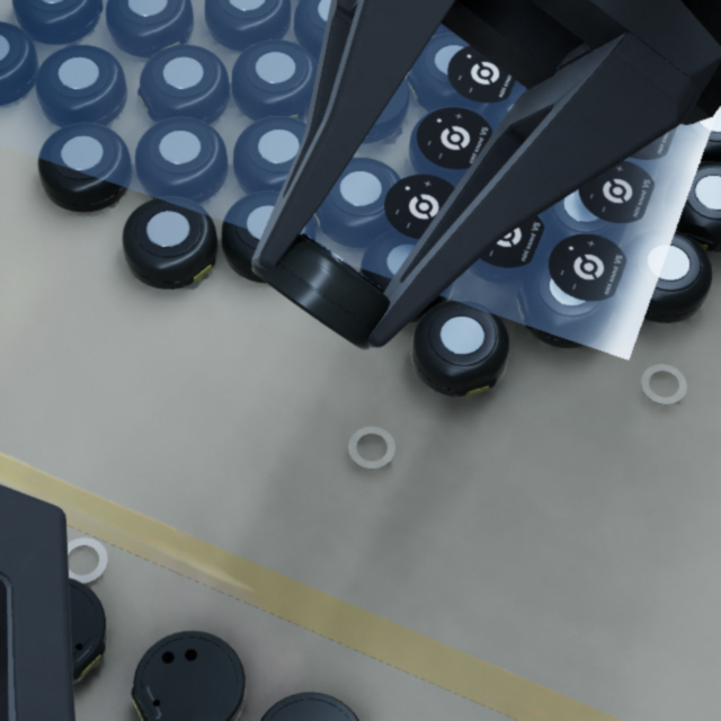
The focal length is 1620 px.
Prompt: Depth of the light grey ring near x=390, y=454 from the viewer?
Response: 47.9 cm

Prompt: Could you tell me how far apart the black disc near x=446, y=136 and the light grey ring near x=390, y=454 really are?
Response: 10.8 cm

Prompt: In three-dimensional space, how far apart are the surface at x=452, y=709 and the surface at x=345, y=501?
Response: 6.8 cm

